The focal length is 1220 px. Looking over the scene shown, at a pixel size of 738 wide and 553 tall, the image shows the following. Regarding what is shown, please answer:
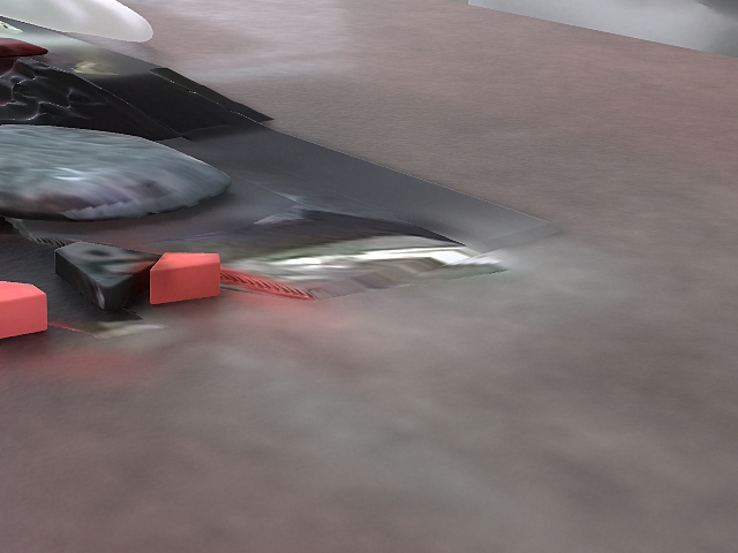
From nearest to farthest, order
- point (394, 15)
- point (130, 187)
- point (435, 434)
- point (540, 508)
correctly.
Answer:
point (540, 508), point (435, 434), point (130, 187), point (394, 15)

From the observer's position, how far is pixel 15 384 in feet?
1.48

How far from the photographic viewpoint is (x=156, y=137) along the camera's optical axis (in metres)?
0.78

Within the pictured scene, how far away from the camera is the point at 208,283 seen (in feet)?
1.77

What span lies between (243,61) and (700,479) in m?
0.72

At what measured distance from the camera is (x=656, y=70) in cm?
113.7

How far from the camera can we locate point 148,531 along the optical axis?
36.5 cm

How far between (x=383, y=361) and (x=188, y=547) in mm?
151

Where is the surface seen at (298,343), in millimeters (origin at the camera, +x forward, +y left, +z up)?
(501, 29, -28)

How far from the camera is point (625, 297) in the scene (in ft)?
1.89

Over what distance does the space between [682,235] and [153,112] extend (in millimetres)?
342

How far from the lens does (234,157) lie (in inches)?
29.58

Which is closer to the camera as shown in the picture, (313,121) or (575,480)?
(575,480)

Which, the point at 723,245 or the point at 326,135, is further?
the point at 326,135

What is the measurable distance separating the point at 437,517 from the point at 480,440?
0.183 feet

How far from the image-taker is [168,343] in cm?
49.3

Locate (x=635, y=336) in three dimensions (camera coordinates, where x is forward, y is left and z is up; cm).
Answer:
(53.1, -11.6, -2.6)
